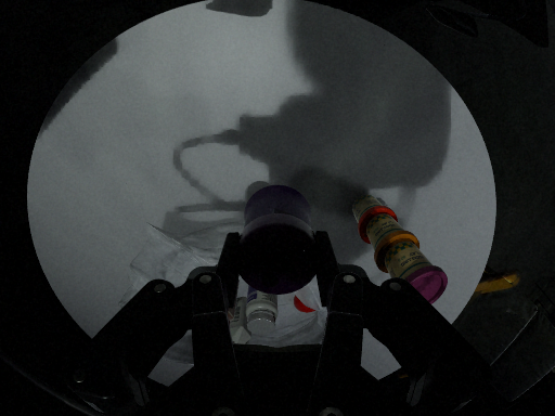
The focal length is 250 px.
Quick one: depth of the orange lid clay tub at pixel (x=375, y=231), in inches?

10.2 in

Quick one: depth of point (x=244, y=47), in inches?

9.5 in

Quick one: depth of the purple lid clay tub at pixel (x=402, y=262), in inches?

8.1 in

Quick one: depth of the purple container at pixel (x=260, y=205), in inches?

5.9 in

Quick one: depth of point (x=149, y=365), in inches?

3.1 in

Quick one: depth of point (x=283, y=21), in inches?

9.0 in

